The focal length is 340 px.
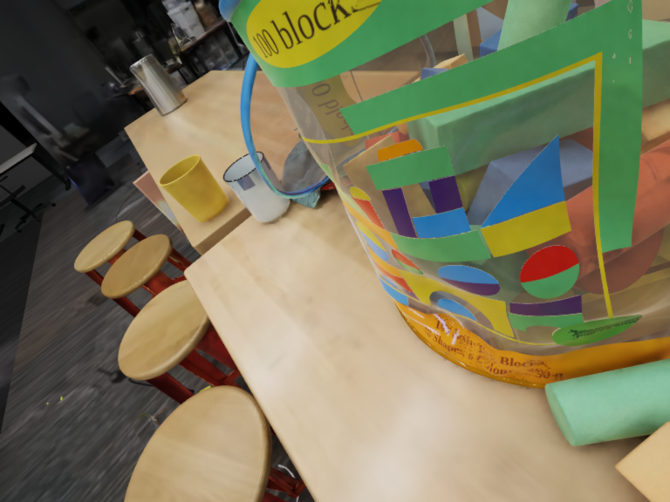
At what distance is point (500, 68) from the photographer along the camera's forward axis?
0.11 m

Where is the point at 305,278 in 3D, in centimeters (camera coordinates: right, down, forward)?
(-3.8, 3.5, 43.3)

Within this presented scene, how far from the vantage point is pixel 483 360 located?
0.26 m

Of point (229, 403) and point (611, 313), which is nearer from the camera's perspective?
point (611, 313)

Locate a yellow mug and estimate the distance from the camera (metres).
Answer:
(192, 179), 0.598 metres

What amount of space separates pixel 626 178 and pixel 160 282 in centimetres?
147.6

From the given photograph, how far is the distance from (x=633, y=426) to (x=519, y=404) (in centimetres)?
6.6

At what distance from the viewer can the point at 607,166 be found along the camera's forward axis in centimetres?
13.1

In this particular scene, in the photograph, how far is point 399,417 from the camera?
0.28 m

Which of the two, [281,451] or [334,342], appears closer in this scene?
[334,342]

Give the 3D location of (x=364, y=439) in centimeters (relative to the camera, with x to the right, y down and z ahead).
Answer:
(2.4, 15.4, 27.4)

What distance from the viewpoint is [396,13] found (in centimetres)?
10.9

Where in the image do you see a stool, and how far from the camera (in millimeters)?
(116, 238), 1669 millimeters

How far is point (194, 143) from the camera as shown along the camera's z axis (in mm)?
1074

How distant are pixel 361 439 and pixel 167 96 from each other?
5.725ft

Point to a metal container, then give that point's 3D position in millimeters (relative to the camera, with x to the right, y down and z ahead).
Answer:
(161, 90), at (-793, -737, 1542)

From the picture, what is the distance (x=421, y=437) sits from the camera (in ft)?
0.85

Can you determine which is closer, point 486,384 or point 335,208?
point 486,384

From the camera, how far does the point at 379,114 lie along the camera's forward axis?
0.456ft

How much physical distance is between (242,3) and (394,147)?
0.09 m
